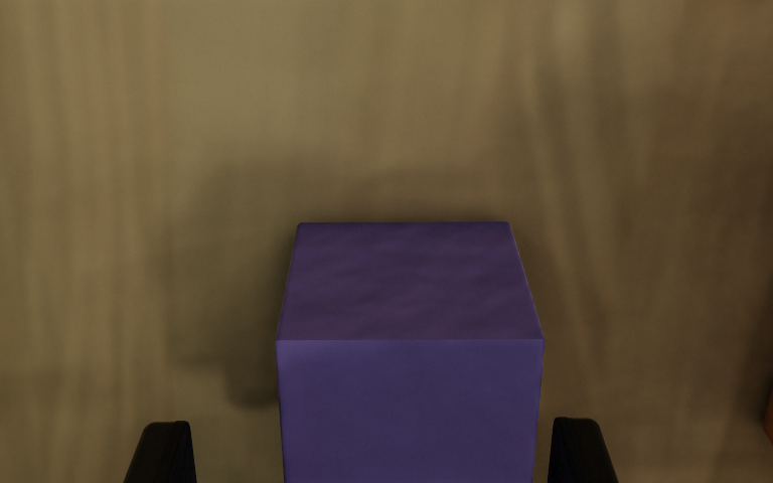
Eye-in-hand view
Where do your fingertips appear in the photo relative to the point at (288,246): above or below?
In the photo, the fingertips are below the point at (288,246).
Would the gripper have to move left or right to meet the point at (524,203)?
right
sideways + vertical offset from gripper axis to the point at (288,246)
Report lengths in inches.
Go 0.6 in to the left and 1.2 in up.
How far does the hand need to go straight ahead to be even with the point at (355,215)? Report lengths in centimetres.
The point at (355,215) is 1.7 cm ahead.
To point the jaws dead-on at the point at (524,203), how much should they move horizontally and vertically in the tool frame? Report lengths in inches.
To line the gripper up with the point at (524,203) in its own frame, it should move 1.0 in to the right and 1.5 in up.
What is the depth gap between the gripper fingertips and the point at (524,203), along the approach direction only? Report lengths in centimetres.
1.7 cm ahead.
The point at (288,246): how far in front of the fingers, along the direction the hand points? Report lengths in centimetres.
1.7 cm from the fingertips.
